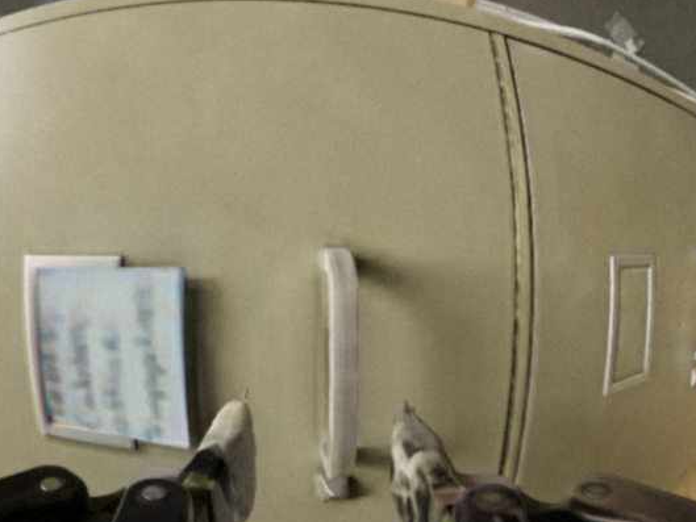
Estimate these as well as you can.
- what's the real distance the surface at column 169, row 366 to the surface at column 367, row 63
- 16.2cm
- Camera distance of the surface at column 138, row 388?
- 13.3cm
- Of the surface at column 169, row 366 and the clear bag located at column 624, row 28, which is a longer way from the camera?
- the clear bag located at column 624, row 28
